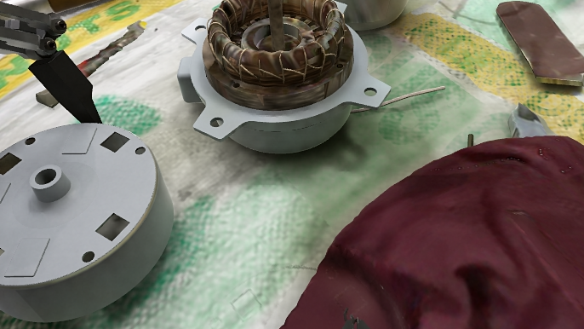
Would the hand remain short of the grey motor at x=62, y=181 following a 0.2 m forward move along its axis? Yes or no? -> no
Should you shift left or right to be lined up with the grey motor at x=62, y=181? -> left
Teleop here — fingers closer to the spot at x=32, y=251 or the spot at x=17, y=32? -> spot at x=32, y=251
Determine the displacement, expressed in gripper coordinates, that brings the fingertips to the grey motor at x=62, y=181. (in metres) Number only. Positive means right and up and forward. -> -0.139, 0.021, 0.101
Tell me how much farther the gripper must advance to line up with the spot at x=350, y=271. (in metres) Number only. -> 0.115
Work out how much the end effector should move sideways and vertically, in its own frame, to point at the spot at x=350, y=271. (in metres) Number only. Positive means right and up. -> 0.005, -0.030
